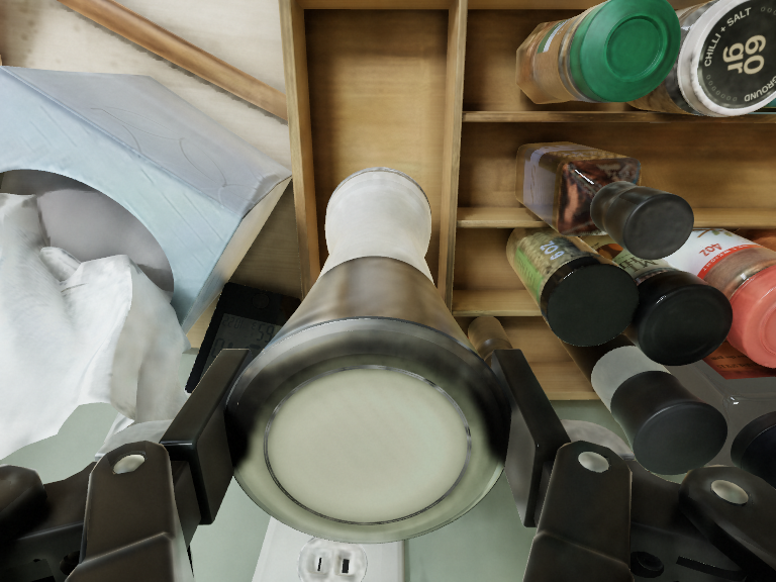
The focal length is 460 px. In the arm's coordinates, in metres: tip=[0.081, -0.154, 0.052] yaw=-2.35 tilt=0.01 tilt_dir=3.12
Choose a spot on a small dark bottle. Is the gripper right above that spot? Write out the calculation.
Small dark bottle: at (578, 190)
Going straight down, the gripper lands at: (374, 319)
Error right in the image ≈ 0.098 m
Error up in the image ≈ 0.026 m
Image right, in the arm's axes = (cos(yaw), sin(yaw)) = (cos(-2.35), sin(-2.35)) = (-0.703, -0.711)
Image up, in the arm's axes = (-sin(yaw), cos(yaw)) = (0.711, -0.703)
Move = error right · image right + error up · image up = 0.098 · (-0.703, -0.711) + 0.026 · (0.711, -0.703) = (-0.050, -0.088) m
Target = tip + move = (0.081, -0.154) + (-0.050, -0.088) = (0.031, -0.242) m
Distance to move = √((-0.050)² + (-0.088)²) = 0.101 m
Lined up (within 0.02 m)? 0.101 ≥ 0.02, so no
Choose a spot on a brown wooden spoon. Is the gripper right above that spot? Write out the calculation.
Brown wooden spoon: at (148, 38)
Going straight down, the gripper lands at: (374, 319)
Error right in the image ≈ -0.142 m
Error up in the image ≈ 0.103 m
Image right, in the arm's axes = (cos(yaw), sin(yaw)) = (cos(-2.35), sin(-2.35)) = (-0.703, -0.711)
Image up, in the arm's axes = (-sin(yaw), cos(yaw)) = (0.711, -0.703)
Move = error right · image right + error up · image up = -0.142 · (-0.703, -0.711) + 0.103 · (0.711, -0.703) = (0.173, 0.029) m
Target = tip + move = (0.081, -0.154) + (0.173, 0.029) = (0.254, -0.125) m
Distance to move = √(0.173² + 0.029²) = 0.175 m
Lined up (within 0.02 m)? 0.175 ≥ 0.02, so no
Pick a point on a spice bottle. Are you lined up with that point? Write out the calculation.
Spice bottle: at (549, 45)
Going straight down, the gripper lands at: (374, 319)
Error right in the image ≈ 0.086 m
Error up in the image ≈ 0.092 m
Image right, in the arm's axes = (cos(yaw), sin(yaw)) = (cos(-2.35), sin(-2.35)) = (-0.703, -0.711)
Image up, in the arm's axes = (-sin(yaw), cos(yaw)) = (0.711, -0.703)
Move = error right · image right + error up · image up = 0.086 · (-0.703, -0.711) + 0.092 · (0.711, -0.703) = (0.005, -0.126) m
Target = tip + move = (0.081, -0.154) + (0.005, -0.126) = (0.086, -0.280) m
Distance to move = √(0.005² + (-0.126)²) = 0.126 m
Lined up (within 0.02 m)? 0.126 ≥ 0.02, so no
